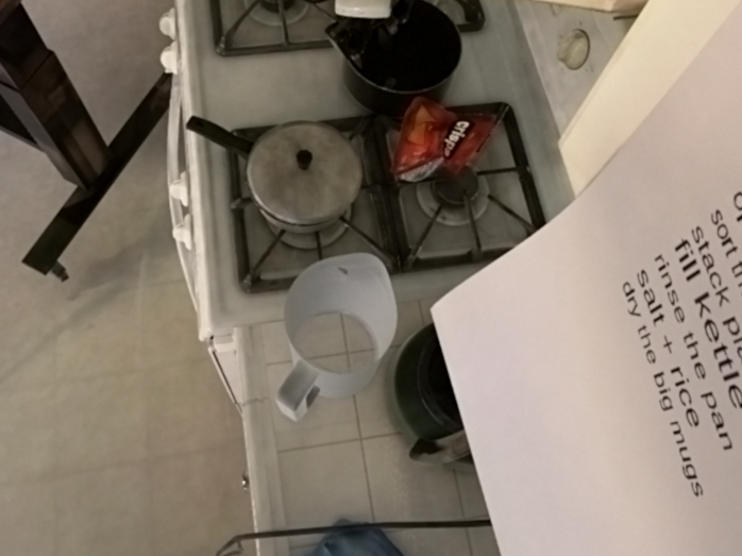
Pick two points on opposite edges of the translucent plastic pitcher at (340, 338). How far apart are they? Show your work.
Physical span ≈ 13.2 cm
Edges: (287, 333), (390, 343)
Apparent span = √((390 - 287)² + (343 - 333)²) = 103 px
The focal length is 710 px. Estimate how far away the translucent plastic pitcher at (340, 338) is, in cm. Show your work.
Distance from the camera = focal length · physical span / apparent span = 710 · 13.2 / 103 = 91.0 cm
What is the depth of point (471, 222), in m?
1.038
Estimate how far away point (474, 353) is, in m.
0.706
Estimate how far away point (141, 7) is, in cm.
232.1
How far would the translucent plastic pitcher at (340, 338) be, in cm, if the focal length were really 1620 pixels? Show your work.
Distance from the camera = focal length · physical span / apparent span = 1620 · 13.2 / 103 = 207.6 cm
